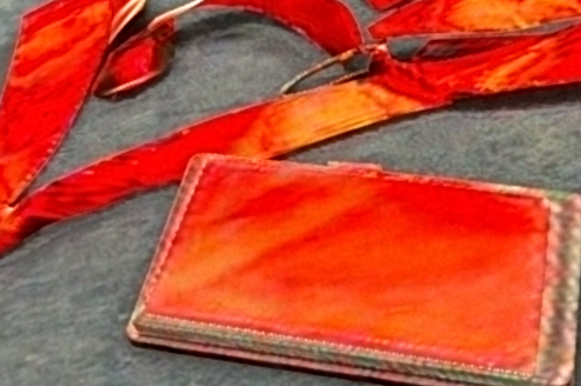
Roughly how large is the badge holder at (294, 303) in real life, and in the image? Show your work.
Actual size ≈ 12.8 cm
Edge pixels: (160, 240), (578, 304)
Apparent size = √((578 − 160)² + (304 − 240)²) = 423 px
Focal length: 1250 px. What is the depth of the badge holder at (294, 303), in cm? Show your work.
Distance from the camera = focal length × actual size ÷ apparent size = 1250 × 12.8 ÷ 423 = 37.8 cm
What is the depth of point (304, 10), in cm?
48.6
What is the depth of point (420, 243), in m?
0.38
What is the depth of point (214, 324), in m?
0.36
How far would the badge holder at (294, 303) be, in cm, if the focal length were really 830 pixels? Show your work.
Distance from the camera = focal length × actual size ÷ apparent size = 830 × 12.8 ÷ 423 = 25.1 cm
